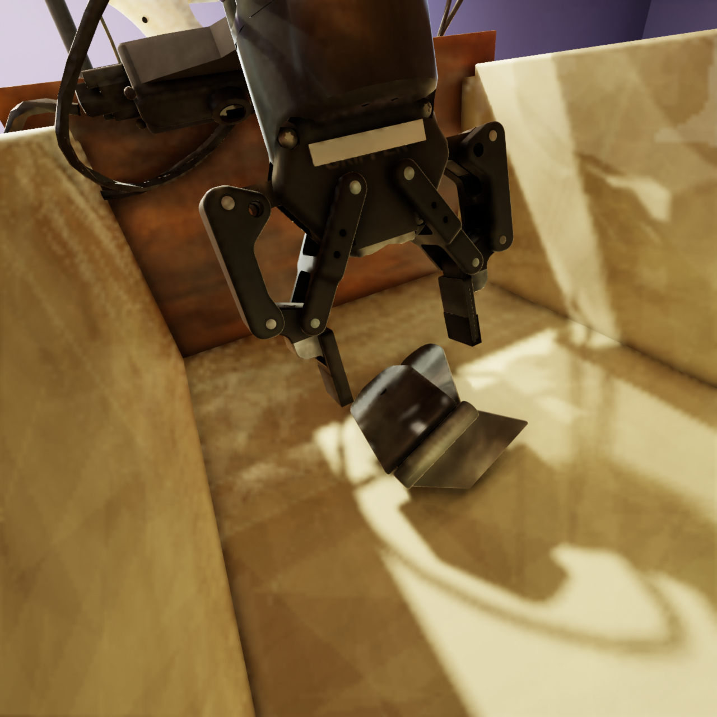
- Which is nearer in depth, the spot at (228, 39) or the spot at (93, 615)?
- The spot at (93, 615) is the nearer one.
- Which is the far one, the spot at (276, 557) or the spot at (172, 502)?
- The spot at (276, 557) is further.
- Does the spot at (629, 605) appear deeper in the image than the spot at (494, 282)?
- Nope.
